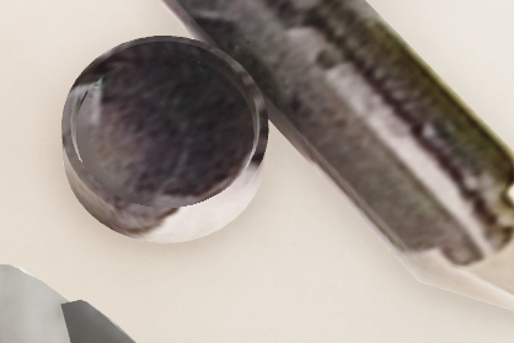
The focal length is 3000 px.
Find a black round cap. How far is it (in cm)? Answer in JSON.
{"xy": [137, 132], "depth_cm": 63.7}
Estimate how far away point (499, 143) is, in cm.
63.1
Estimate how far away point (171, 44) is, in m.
0.643
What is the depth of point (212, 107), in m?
0.639
